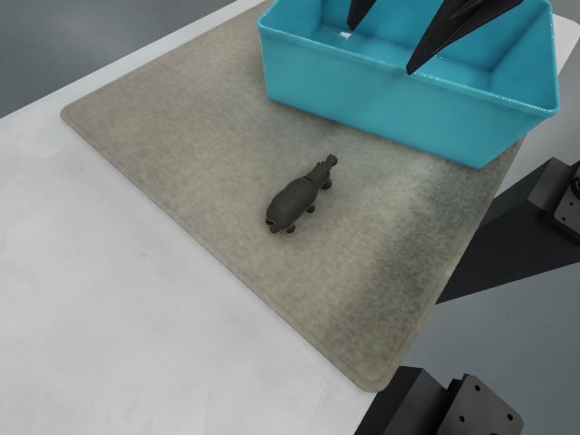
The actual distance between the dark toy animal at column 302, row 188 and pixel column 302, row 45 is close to 15.9 cm.
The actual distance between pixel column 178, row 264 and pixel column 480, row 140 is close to 35.5 cm.
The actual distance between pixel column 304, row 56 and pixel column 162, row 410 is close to 36.6 cm.
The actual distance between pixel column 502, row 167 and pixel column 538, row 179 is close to 24.0 cm.
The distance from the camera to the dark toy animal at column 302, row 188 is 25.6 cm.
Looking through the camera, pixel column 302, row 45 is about 28.2 cm away.
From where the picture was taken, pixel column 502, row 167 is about 33.7 cm away.
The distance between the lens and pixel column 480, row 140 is 29.3 cm.
